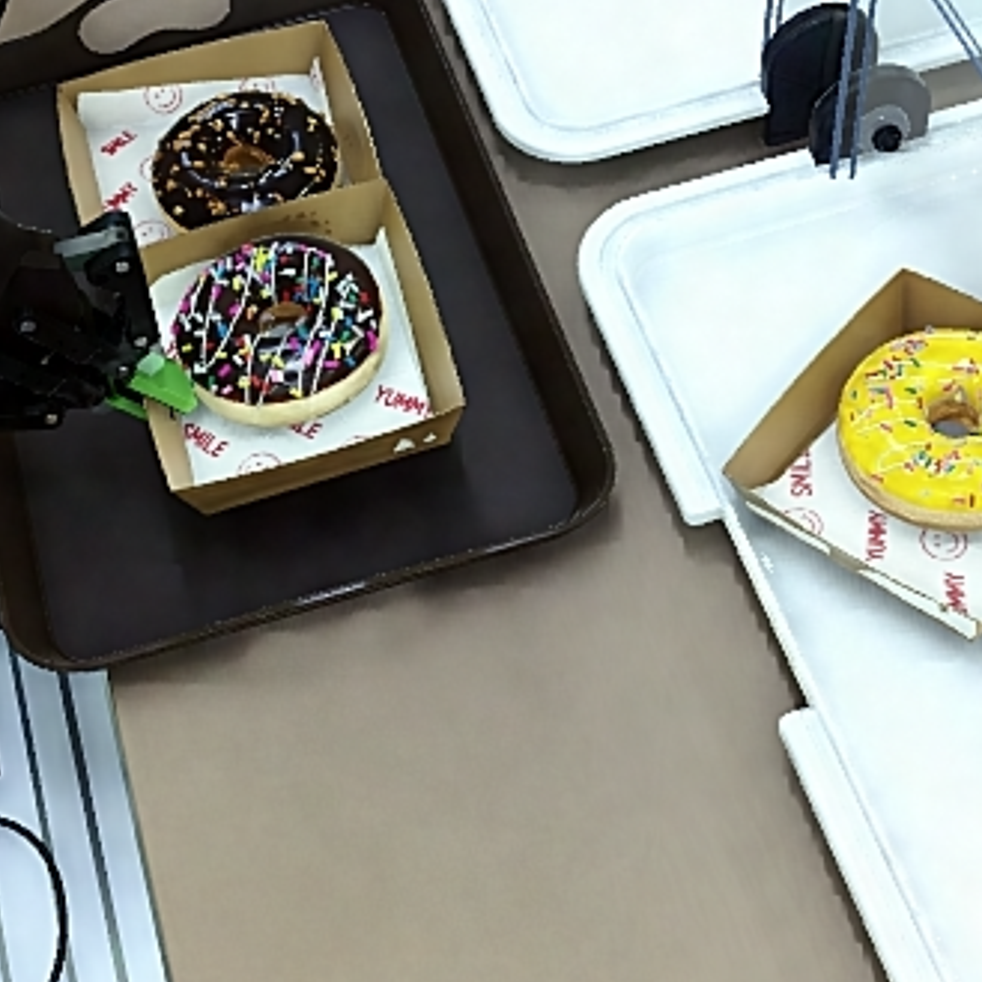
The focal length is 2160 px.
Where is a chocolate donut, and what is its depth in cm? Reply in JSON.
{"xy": [204, 323], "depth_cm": 94.7}
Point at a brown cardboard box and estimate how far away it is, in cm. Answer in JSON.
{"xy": [362, 216], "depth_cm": 99.7}
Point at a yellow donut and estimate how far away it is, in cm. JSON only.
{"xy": [884, 458], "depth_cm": 90.6}
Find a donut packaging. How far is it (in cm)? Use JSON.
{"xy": [843, 514], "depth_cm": 92.4}
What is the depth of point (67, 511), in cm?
97.9
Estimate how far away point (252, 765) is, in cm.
89.5
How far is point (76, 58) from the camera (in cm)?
114.9
